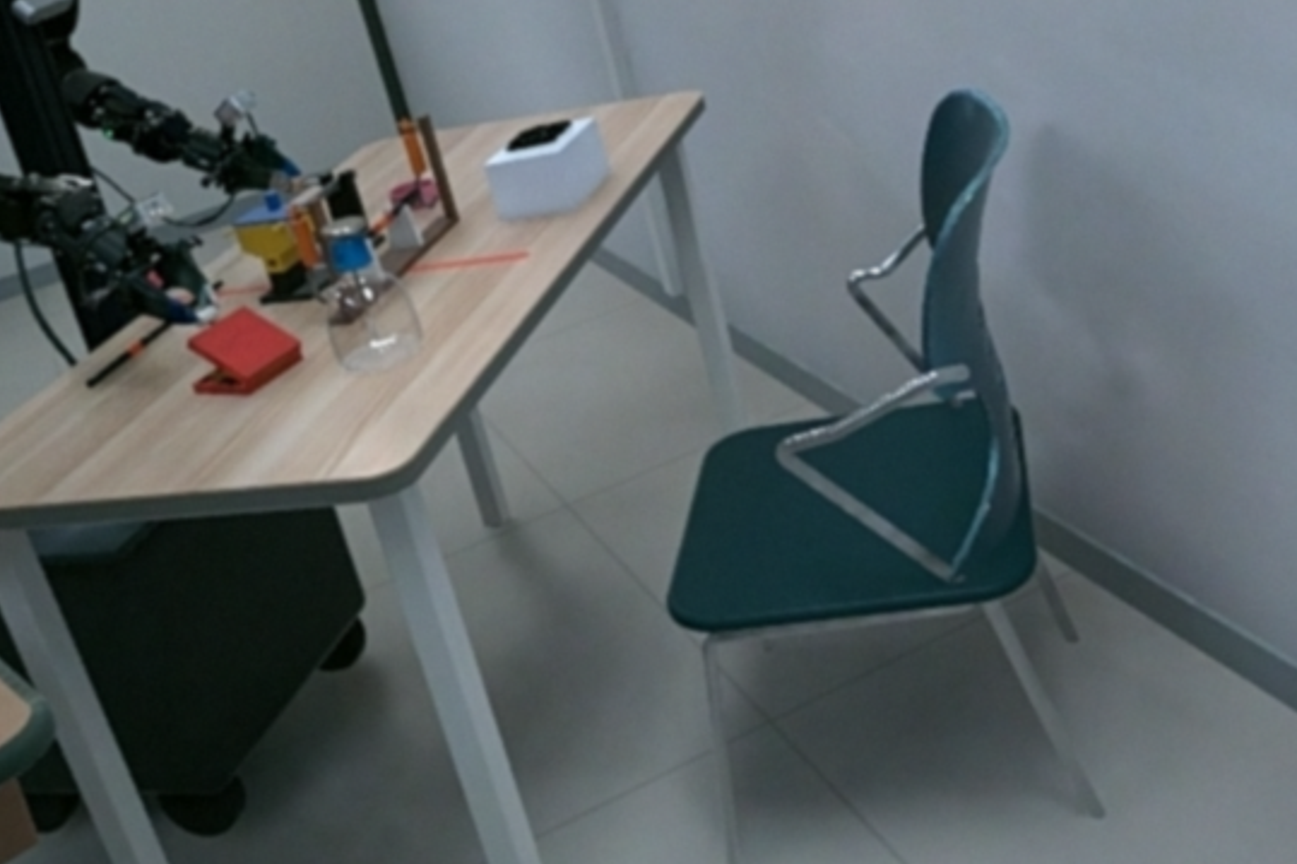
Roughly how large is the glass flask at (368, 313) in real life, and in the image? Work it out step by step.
True size ≈ 11.4 cm
Opposite edges: (354, 269), (388, 372)
Apparent size = √((388 − 354)² + (372 − 269)²) = 108 px
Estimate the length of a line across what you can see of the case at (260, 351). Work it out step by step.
True size ≈ 11.6 cm
Opposite edges: (190, 351), (300, 351)
Apparent size = 300 − 190 = 110 px
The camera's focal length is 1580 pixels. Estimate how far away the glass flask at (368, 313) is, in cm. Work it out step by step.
Depth = focal length × true size / apparent size = 1580 × 11.4 / 108 = 166.8 cm
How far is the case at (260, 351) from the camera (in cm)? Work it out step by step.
Depth = focal length × true size / apparent size = 1580 × 11.6 / 110 = 166.6 cm
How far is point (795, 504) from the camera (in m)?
1.932
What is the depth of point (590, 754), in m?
2.157
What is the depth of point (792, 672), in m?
2.223
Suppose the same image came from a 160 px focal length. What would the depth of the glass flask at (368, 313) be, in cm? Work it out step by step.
Depth = focal length × true size / apparent size = 160 × 11.4 / 108 = 16.9 cm
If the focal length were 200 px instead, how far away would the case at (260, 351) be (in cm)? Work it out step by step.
Depth = focal length × true size / apparent size = 200 × 11.6 / 110 = 21.1 cm
